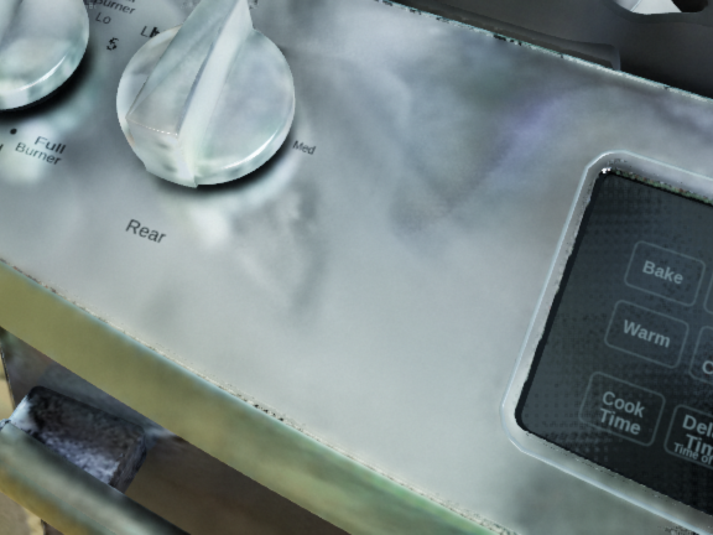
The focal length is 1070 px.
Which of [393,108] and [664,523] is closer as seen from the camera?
[664,523]

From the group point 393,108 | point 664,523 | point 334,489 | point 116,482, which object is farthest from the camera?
point 116,482

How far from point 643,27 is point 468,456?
0.15m

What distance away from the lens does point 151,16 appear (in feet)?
1.10

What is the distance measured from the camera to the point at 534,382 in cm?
28.9

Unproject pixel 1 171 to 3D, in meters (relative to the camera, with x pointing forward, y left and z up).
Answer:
(0.315, 0.105, 0.029)

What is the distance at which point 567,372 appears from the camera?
0.950 feet

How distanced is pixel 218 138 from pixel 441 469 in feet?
0.36

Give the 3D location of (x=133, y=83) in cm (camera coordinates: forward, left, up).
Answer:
(30.8, 6.5, 5.3)

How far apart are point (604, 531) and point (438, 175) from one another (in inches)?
4.27

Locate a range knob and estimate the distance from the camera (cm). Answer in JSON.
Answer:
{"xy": [182, 109], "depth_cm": 27.9}

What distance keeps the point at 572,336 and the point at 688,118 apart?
7.6cm

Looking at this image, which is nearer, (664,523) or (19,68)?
(664,523)

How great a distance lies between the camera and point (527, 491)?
0.28 meters

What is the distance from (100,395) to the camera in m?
0.42

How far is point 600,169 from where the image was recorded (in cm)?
30.9

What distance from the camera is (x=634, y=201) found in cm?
30.9

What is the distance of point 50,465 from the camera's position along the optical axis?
403 millimetres
